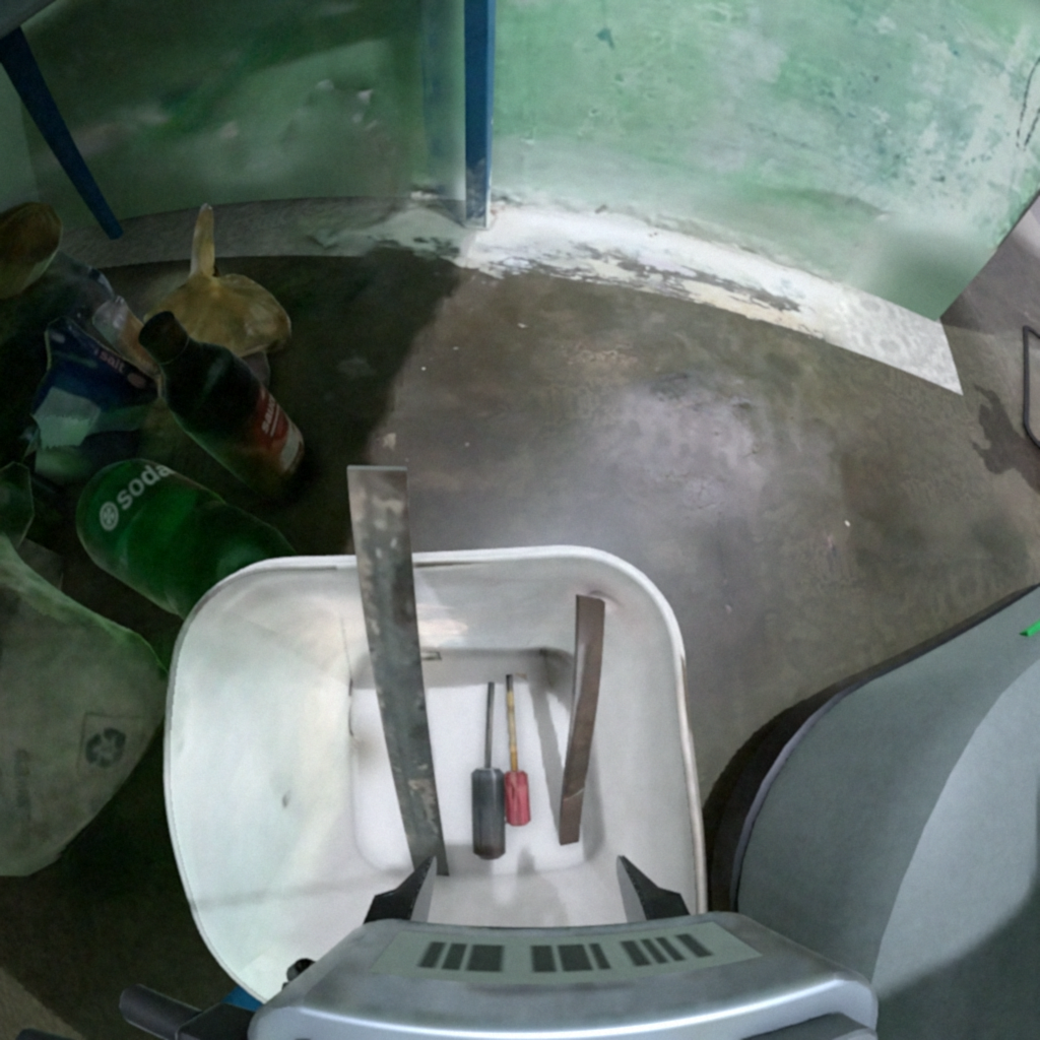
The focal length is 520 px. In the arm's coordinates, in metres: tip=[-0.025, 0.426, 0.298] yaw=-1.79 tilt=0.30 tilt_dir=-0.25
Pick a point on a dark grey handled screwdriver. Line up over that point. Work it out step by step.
Dark grey handled screwdriver: pixel (491, 796)
Spot straight below the gripper: (519, 765)
Gap right in the picture ≈ -0.022 m
Gap up in the picture ≈ -0.022 m
Picture right, in the arm's axes = (cos(yaw), sin(yaw)) = (cos(-1.79), sin(-1.79)) = (-0.217, -0.976)
Picture up, in the arm's axes = (-sin(yaw), cos(yaw)) = (0.976, -0.217)
Move = gap right · picture right + gap up · picture up = -0.022 · (-0.217, -0.976) + (-0.022) · (0.976, -0.217) = (-0.017, 0.026) m
Goal = tip + move = (-0.025, 0.426) + (-0.017, 0.026) = (-0.042, 0.452) m
Distance to move = √((-0.017)² + 0.026²) = 0.031 m
Lined up before the move (within 0.02 m)? 0.031 ≥ 0.02, so no
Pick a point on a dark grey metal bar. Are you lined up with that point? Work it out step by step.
Dark grey metal bar: pixel (404, 708)
Spot straight below the gripper: (519, 765)
Gap right in the picture ≈ -0.061 m
Gap up in the picture ≈ 0.051 m
Picture right, in the arm's axes = (cos(yaw), sin(yaw)) = (cos(-1.79), sin(-1.79)) = (-0.217, -0.976)
Picture up, in the arm's axes = (-sin(yaw), cos(yaw)) = (0.976, -0.217)
Move = gap right · picture right + gap up · picture up = -0.061 · (-0.217, -0.976) + 0.051 · (0.976, -0.217) = (0.063, 0.048) m
Goal = tip + move = (-0.025, 0.426) + (0.063, 0.048) = (0.038, 0.474) m
Distance to move = √(0.063² + 0.048²) = 0.079 m
Lined up (within 0.02 m)? 0.079 ≥ 0.02, so no
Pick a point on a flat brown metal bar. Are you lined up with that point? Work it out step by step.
Flat brown metal bar: pixel (589, 626)
Spot straight below the gripper: (519, 765)
Gap right in the picture ≈ 0.033 m
Gap up in the picture ≈ 0.094 m
Picture right, in the arm's axes = (cos(yaw), sin(yaw)) = (cos(-1.79), sin(-1.79)) = (-0.217, -0.976)
Picture up, in the arm's axes = (-sin(yaw), cos(yaw)) = (0.976, -0.217)
Move = gap right · picture right + gap up · picture up = 0.033 · (-0.217, -0.976) + 0.094 · (0.976, -0.217) = (0.085, -0.053) m
Goal = tip + move = (-0.025, 0.426) + (0.085, -0.053) = (0.060, 0.373) m
Distance to move = √(0.085² + (-0.053)²) = 0.100 m
Lined up (within 0.02 m)? 0.100 ≥ 0.02, so no
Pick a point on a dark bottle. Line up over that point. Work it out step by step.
Dark bottle: pixel (242, 423)
Spot straight below the gripper: (519, 765)
Gap right in the picture ≈ -0.215 m
Gap up in the picture ≈ 0.246 m
Picture right, in the arm's axes = (cos(yaw), sin(yaw)) = (cos(-1.79), sin(-1.79)) = (-0.217, -0.976)
Picture up, in the arm's axes = (-sin(yaw), cos(yaw)) = (0.976, -0.217)
Move = gap right · picture right + gap up · picture up = -0.215 · (-0.217, -0.976) + 0.246 · (0.976, -0.217) = (0.287, 0.156) m
Goal = tip + move = (-0.025, 0.426) + (0.287, 0.156) = (0.262, 0.582) m
Distance to move = √(0.287² + 0.156²) = 0.327 m
Lined up before the move (within 0.02 m)? 0.327 ≥ 0.02, so no
